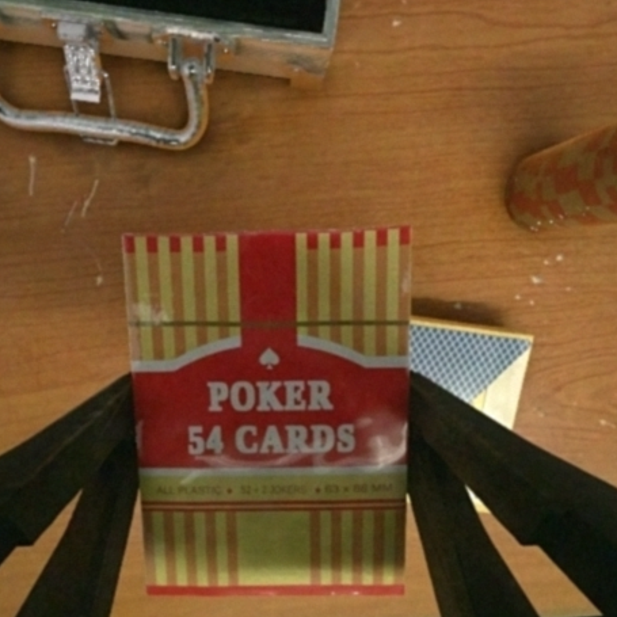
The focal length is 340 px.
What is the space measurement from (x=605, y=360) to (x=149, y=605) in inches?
11.23

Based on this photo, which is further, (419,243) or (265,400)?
(419,243)

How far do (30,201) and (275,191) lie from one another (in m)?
0.123

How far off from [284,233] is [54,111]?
6.02 inches

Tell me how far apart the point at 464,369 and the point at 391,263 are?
11.3 cm

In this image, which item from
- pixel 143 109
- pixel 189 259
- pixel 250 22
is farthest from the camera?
pixel 143 109

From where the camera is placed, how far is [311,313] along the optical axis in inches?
3.09

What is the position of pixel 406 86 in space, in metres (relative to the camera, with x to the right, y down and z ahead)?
(0.045, -0.108, 0.173)

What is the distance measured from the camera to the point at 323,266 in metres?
0.078

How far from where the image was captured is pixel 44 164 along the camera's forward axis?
15.3 cm

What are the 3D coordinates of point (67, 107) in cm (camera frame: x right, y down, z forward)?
(-11.8, -9.8, 15.2)

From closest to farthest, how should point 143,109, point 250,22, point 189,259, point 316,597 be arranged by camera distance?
1. point 189,259
2. point 250,22
3. point 143,109
4. point 316,597

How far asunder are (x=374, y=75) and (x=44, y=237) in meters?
0.182

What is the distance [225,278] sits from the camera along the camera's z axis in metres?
0.076

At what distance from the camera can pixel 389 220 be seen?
180 millimetres

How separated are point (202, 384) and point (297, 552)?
4.9cm

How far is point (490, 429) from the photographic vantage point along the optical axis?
0.221 ft

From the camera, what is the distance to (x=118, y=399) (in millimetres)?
71

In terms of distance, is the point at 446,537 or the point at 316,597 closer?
the point at 446,537

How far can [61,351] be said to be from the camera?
165 millimetres

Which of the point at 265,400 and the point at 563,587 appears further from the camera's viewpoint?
the point at 563,587

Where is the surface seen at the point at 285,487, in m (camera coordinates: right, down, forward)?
(-0.006, 0.043, 0.083)

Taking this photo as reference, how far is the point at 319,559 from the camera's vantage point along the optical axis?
0.087 metres
